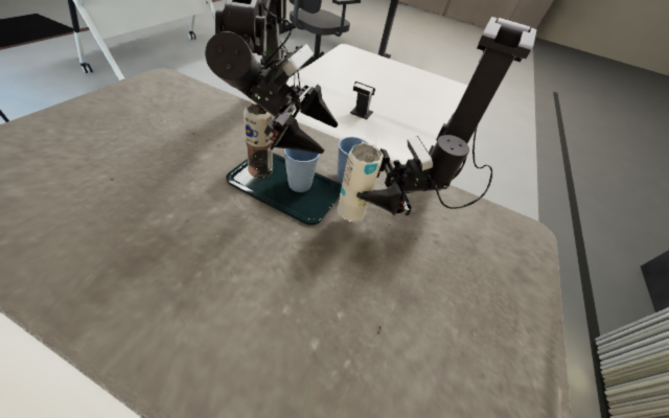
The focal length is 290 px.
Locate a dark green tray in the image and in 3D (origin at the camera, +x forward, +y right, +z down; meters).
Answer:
(323, 194), at (0.728, -0.027, -0.035)

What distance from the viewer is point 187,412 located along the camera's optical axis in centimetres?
41.0

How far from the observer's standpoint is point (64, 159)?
0.690m

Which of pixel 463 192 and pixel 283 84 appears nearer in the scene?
pixel 283 84

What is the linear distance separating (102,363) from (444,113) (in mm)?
1179

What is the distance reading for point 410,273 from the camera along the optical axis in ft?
2.030

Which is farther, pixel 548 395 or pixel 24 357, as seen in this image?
pixel 548 395

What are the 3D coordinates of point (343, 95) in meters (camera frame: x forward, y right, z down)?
(1.090, 0.033, -0.425)

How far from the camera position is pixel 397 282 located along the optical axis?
0.599m

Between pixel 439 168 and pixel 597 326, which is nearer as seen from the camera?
pixel 439 168

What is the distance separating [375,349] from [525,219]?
568mm

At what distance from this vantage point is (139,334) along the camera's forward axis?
1.527 feet

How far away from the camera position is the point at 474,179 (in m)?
2.137

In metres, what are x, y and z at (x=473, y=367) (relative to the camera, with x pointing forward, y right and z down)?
(0.508, 0.242, 0.277)

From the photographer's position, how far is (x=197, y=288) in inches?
20.82

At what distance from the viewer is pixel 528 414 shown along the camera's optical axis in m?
0.471

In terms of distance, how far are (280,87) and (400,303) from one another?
1.477ft

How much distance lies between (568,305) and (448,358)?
1.453 metres
